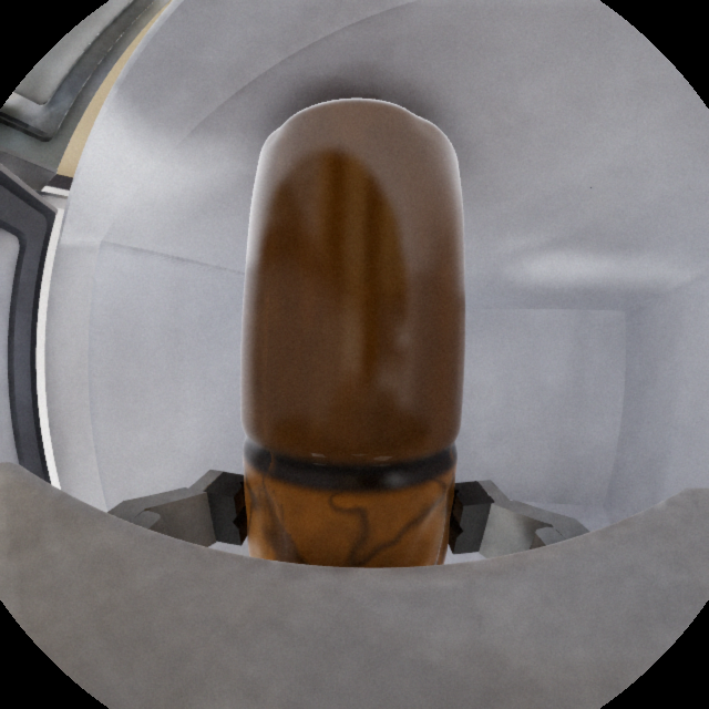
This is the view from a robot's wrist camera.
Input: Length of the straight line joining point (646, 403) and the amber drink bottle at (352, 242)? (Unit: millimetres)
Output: 400 mm
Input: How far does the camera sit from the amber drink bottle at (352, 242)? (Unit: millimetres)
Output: 51 mm
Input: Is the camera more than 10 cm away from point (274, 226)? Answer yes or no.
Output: No
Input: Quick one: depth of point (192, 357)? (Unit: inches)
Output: 8.7 in
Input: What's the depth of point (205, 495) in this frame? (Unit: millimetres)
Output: 68 mm
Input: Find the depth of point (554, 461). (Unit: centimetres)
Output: 36.1 cm
